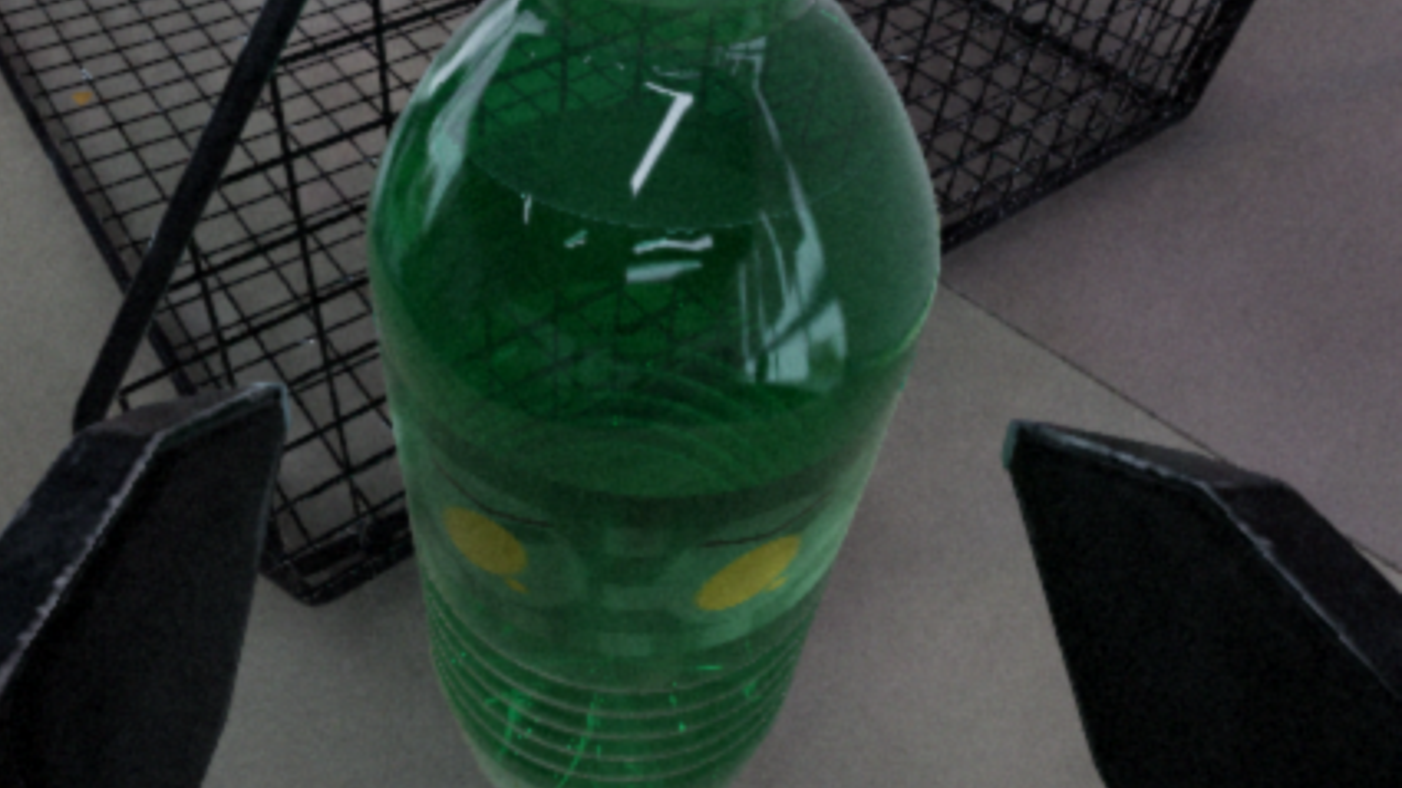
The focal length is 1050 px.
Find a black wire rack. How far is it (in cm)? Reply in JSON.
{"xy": [179, 225], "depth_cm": 11.8}
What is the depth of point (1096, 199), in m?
0.277
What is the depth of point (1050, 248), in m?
0.263
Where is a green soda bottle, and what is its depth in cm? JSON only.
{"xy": [658, 331], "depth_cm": 8.4}
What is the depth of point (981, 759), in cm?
17.5
